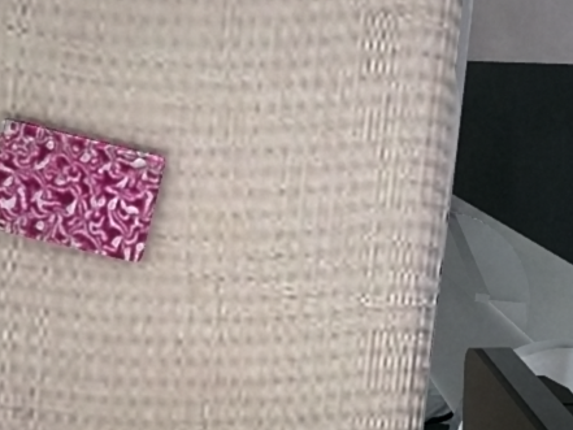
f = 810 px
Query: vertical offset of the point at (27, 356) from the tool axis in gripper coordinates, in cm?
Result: 11.0 centimeters down
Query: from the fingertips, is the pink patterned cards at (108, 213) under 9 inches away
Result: No
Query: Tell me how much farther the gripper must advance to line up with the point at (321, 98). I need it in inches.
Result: Roughly 11.5 inches
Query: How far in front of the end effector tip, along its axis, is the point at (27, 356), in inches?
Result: Roughly 11.2 inches
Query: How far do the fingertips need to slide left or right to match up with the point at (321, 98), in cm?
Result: 5.1 centimeters right
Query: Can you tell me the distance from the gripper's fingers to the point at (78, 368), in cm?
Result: Roughly 31.9 centimeters
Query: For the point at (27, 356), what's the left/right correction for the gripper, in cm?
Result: 10.8 centimeters left
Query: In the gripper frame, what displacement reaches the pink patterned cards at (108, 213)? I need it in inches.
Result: 2.4 inches left; 1.2 inches down; 11.1 inches forward
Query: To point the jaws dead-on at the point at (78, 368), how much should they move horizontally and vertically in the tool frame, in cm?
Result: 8.0 centimeters left; 11.7 centimeters down
